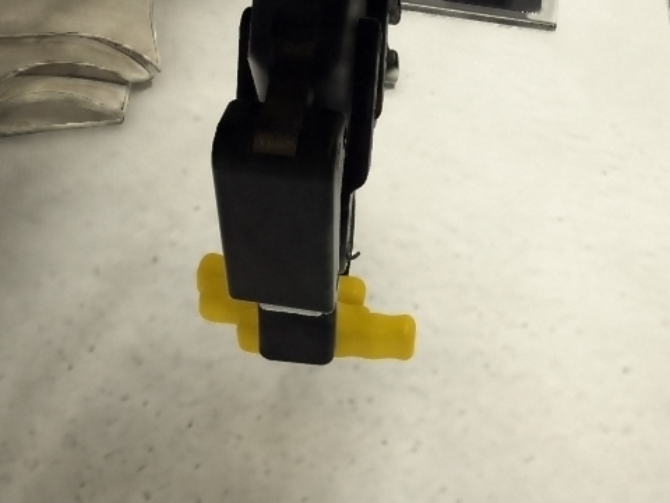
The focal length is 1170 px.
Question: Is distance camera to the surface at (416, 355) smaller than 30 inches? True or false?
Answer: True

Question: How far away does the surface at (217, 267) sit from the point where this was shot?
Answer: 14.2 inches

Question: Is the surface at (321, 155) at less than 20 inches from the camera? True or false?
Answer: True

